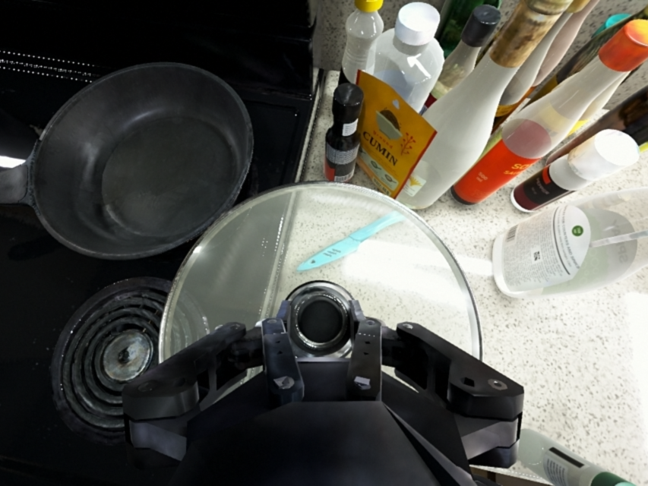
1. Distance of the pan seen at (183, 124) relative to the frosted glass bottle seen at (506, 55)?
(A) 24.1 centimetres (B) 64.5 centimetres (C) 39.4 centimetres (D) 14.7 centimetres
(C) 39.4 centimetres
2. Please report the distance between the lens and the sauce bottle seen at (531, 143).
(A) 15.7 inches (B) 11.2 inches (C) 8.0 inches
(B) 11.2 inches
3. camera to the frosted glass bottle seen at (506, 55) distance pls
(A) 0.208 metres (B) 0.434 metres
(A) 0.208 metres
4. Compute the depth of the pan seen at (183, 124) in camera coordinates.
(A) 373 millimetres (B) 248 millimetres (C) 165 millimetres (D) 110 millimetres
(A) 373 millimetres
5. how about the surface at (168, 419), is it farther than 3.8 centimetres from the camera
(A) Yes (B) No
(A) Yes
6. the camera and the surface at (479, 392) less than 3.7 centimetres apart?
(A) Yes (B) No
(B) No
